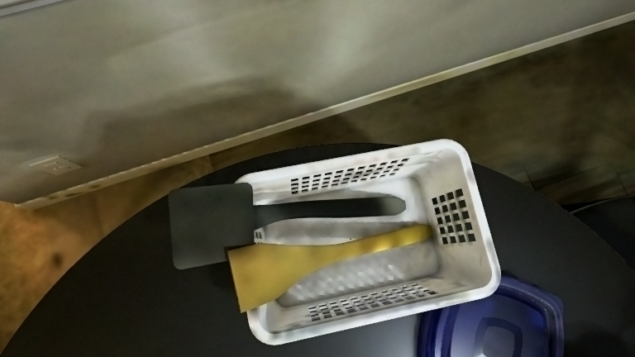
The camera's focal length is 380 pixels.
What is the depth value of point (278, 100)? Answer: The camera is 43.5 in from point (278, 100).
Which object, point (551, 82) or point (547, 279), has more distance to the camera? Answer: That would be point (551, 82).
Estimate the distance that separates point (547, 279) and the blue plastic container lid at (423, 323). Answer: 7.8 in or so.
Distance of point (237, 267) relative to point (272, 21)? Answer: 20.1 in
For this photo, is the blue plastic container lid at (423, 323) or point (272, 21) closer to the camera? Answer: The nearer one is the blue plastic container lid at (423, 323).
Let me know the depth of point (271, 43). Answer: Close to 31.7 in.
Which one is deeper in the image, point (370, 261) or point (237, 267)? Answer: My answer is point (370, 261).
